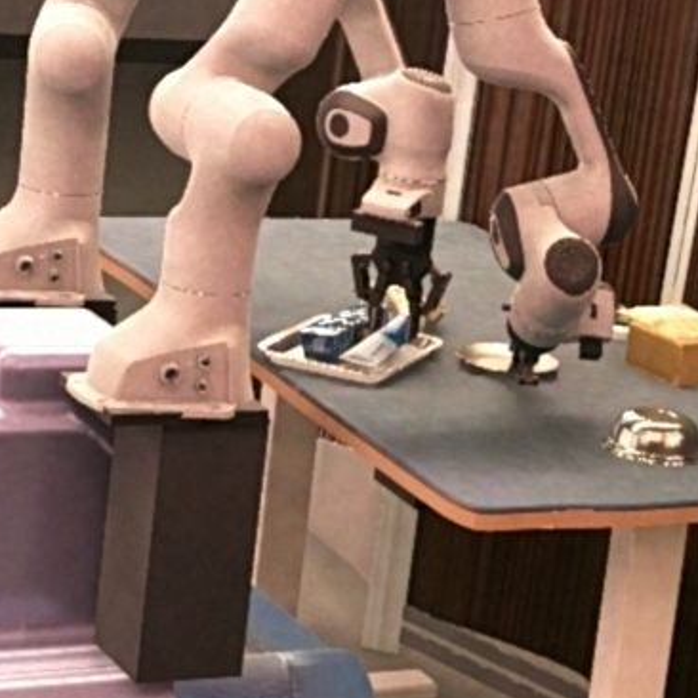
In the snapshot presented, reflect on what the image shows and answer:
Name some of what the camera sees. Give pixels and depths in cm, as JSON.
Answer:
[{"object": "brown cardboard box", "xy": [676, 370], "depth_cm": 418.0}, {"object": "silver bowl", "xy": [672, 430], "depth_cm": 383.1}, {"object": "yellow snack bag", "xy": [683, 323], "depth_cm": 422.7}]

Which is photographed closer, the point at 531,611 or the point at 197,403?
the point at 197,403

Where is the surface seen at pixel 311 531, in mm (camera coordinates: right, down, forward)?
(-64, 316, 5535)

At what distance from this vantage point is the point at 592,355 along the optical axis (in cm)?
394.8

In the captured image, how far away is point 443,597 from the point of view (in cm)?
512.1

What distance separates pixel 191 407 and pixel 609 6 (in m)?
1.286

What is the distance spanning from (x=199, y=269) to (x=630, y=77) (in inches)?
46.78

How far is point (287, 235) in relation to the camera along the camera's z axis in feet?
15.712

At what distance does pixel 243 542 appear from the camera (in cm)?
386.4

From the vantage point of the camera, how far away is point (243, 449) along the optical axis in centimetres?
382.8

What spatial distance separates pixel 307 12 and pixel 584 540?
1.394 m

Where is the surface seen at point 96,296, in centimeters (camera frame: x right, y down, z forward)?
(-33.6, -7.0, 424.6)

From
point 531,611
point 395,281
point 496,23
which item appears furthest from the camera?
point 531,611

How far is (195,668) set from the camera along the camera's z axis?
152.94 inches

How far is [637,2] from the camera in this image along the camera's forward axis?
15.491 feet

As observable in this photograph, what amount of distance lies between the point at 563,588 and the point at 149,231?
85.0 cm

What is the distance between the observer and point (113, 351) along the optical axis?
377.2cm

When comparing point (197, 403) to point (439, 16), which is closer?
point (197, 403)
